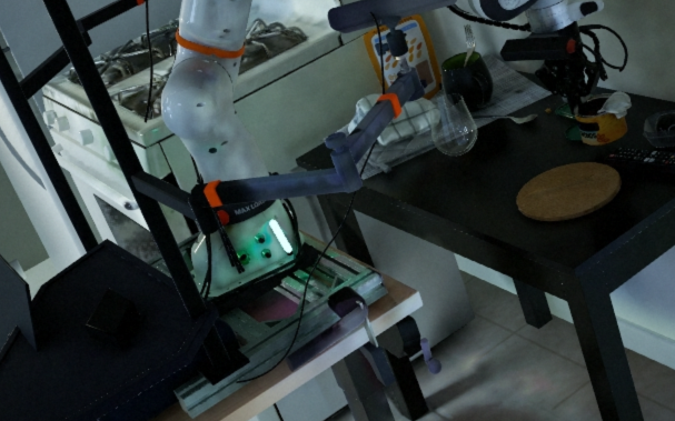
Question: What is the distance between the camera and the surface at (228, 166)? Report lengths in cm. Leave out the unit.
Answer: 194

Question: camera distance: the grey quilted pot holder near (389, 153) less than the small black block near (115, 322)?
Answer: no

Question: camera to the round cork board near (575, 198) distance pls
Report lengths in cm. Leave out the unit.
Answer: 195

Question: So how far away from us is the surface at (230, 242) in this picture? Report lengths in cm. Leave out the unit.
Answer: 196

